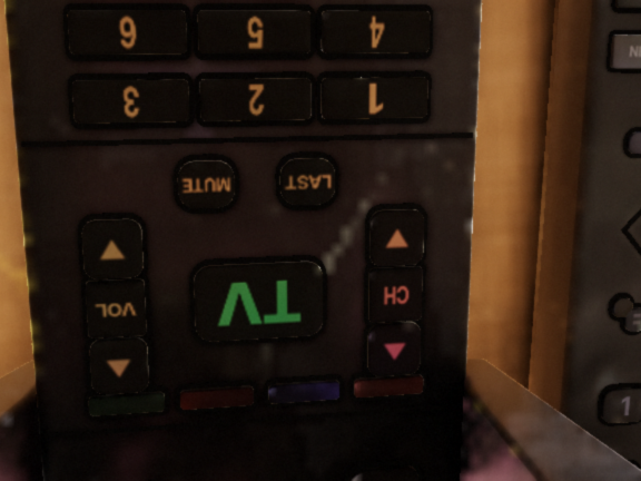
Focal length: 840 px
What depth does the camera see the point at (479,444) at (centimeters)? 9.9 cm
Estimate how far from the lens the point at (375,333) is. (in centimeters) 10.2 cm
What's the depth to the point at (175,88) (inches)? 3.6 in
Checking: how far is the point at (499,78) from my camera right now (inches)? 5.6 in
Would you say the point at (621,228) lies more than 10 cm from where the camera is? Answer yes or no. yes
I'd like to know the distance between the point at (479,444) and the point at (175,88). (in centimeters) 5.4 cm
